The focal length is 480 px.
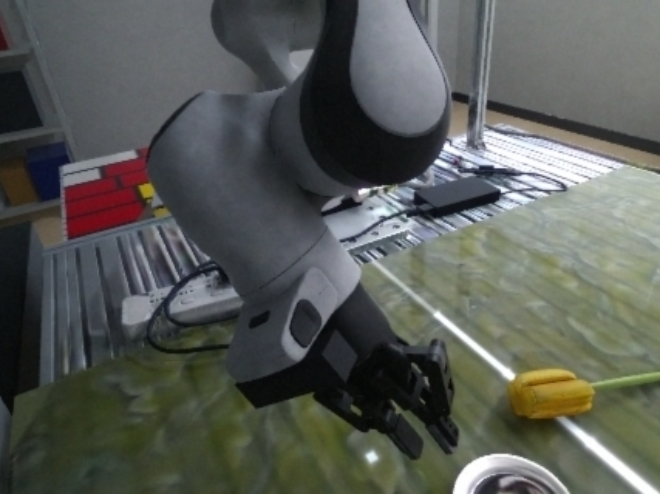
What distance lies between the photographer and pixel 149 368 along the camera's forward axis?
2.036ft

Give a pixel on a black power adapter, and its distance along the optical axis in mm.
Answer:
(438, 201), 919 mm

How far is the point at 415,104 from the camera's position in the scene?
272 millimetres

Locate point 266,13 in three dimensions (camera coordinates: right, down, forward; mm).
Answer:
(-98, -361, 731)

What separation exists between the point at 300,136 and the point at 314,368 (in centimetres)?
15.0

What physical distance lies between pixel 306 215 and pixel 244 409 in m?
0.302

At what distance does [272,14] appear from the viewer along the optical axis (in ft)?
2.405

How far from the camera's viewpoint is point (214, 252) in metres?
0.335

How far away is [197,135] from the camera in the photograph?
31.0 centimetres

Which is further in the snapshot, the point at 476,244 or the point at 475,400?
the point at 476,244

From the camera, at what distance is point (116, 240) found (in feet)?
3.160

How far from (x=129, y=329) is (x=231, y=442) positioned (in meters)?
0.241

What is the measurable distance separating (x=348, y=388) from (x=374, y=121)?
226 mm

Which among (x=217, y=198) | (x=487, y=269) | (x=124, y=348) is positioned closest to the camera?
(x=217, y=198)

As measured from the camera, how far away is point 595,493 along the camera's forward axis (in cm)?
43.5

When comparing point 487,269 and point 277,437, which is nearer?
point 277,437

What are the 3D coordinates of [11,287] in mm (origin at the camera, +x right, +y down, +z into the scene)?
(-630, 81, 933)

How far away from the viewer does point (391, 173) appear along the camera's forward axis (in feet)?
0.953
